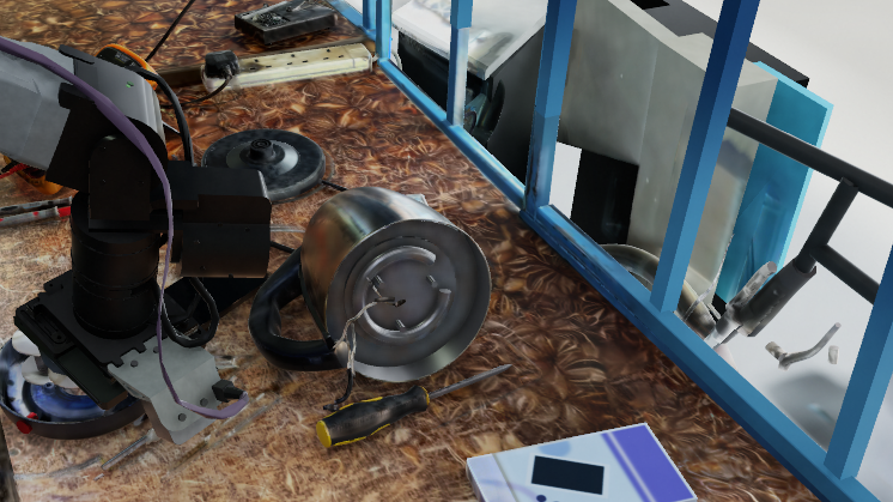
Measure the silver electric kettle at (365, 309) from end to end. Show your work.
Actual size ≈ 17.1 cm
Edge pixels: (312, 371), (445, 218)
Apparent size = sqrt((445 - 312)^2 + (371 - 218)^2) = 203 px
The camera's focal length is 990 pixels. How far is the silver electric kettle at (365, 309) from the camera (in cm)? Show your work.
Depth = focal length * actual size / apparent size = 990 * 17.1 / 203 = 83.4 cm
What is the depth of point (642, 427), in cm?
85.1
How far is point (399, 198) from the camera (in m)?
0.868
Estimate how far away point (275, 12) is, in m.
1.424
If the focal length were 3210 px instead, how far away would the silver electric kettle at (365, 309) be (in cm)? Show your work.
Depth = focal length * actual size / apparent size = 3210 * 17.1 / 203 = 270.4 cm
